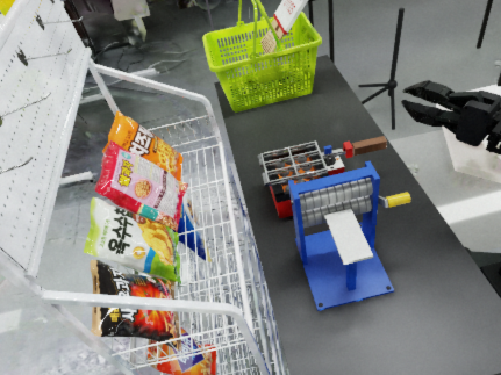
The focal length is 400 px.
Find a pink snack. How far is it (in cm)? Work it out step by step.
Position in the image: (143, 178)
Endpoints: (102, 166), (181, 208)
Size in pixels = sqrt((181 - 102)^2 + (208 - 166)^2) = 89 px
Real size: about 22.1 cm
Depth = focal length * real size / size in pixels = 400 * 22.1 / 89 = 99.3 cm
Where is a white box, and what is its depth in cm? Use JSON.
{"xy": [286, 14], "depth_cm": 122.4}
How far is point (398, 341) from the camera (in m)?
0.76
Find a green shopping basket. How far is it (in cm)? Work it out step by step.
Position in the image: (272, 73)
Endpoints: (220, 29), (312, 91)
Size in pixels = sqrt((312 - 220)^2 + (91 - 29)^2) = 111 px
Real size: about 37.0 cm
Depth = focal length * real size / size in pixels = 400 * 37.0 / 111 = 133.3 cm
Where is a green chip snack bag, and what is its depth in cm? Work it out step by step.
Position in the image: (156, 259)
Endpoints: (90, 225), (179, 257)
Size in pixels = sqrt((179 - 90)^2 + (257 - 225)^2) = 95 px
Real size: about 21.8 cm
Depth = focal length * real size / size in pixels = 400 * 21.8 / 95 = 91.8 cm
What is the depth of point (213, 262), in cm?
209.4
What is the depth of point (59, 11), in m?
0.88
